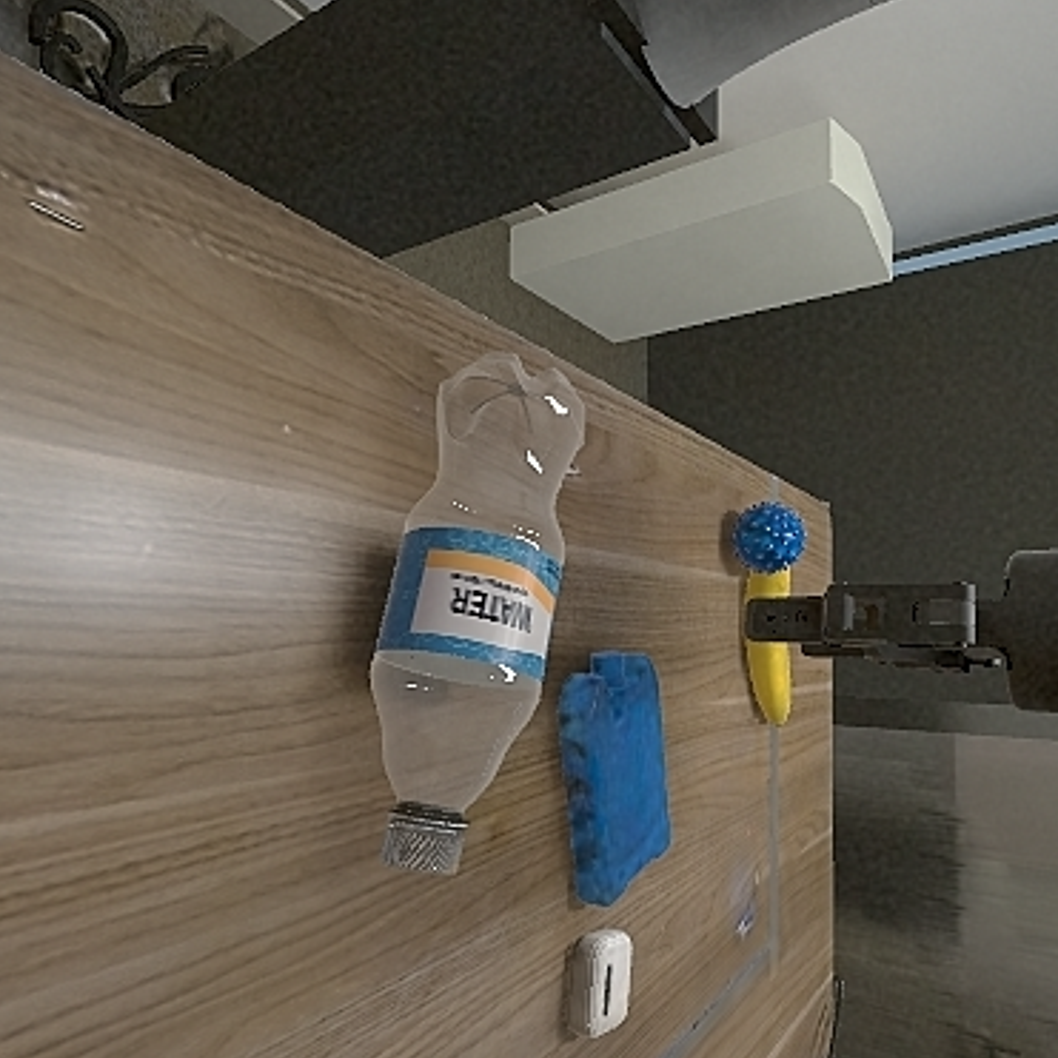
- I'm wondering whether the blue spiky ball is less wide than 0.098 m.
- yep
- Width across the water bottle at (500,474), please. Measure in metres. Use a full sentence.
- The water bottle at (500,474) is approximately 0.066 m in width.
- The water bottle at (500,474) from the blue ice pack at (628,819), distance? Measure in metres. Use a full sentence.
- From the water bottle at (500,474) to the blue ice pack at (628,819) it is 0.241 m.
